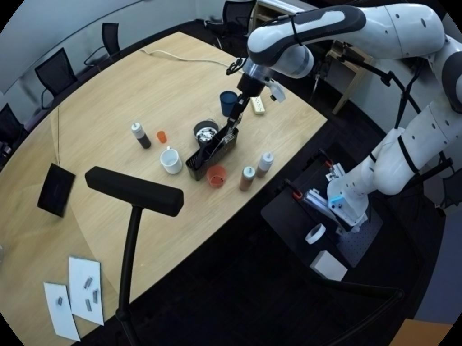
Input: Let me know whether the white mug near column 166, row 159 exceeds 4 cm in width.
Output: yes
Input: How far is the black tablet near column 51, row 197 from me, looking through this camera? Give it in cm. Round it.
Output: Roughly 61 cm from the viewpoint.
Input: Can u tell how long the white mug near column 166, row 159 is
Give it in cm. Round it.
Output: Roughly 11 cm at its longest.
